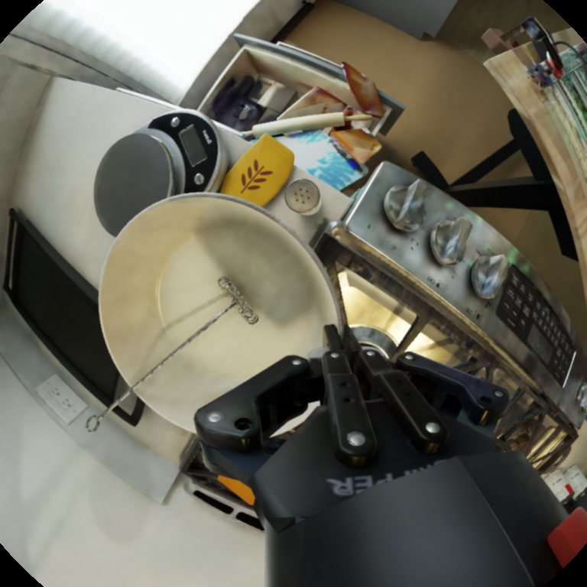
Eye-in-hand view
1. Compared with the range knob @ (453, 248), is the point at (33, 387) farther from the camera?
yes
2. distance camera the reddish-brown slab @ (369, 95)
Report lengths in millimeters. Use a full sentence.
In this image, the depth of the reddish-brown slab @ (369, 95) is roughly 656mm.
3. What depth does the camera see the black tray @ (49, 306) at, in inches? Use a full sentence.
The estimated depth of the black tray @ (49, 306) from the camera is 15.0in.
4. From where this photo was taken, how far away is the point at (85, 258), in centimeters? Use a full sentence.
The range from the camera to the point at (85, 258) is 35.9cm.
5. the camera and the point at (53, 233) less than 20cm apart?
no
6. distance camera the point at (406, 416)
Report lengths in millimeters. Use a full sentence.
From the viewpoint of this photo, the point at (406, 416) is 73mm away.
